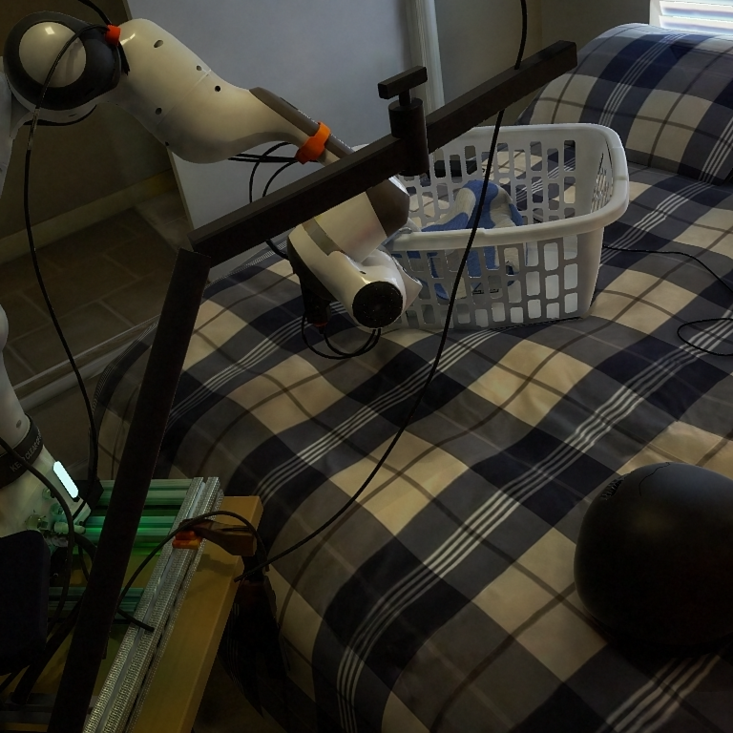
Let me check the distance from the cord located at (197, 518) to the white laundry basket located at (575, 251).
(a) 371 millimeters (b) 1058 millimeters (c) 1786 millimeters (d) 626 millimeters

(b)

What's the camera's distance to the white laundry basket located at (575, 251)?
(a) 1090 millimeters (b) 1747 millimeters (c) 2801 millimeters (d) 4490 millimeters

(b)

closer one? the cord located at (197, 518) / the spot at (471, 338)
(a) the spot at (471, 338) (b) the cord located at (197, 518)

(b)

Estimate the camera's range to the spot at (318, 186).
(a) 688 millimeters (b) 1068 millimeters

(a)

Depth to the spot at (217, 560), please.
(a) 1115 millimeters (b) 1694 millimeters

(a)

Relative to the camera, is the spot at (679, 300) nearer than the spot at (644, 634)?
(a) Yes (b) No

(b)

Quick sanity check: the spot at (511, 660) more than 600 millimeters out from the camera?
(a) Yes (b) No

(a)

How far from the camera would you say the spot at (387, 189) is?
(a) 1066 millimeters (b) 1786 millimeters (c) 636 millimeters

(a)

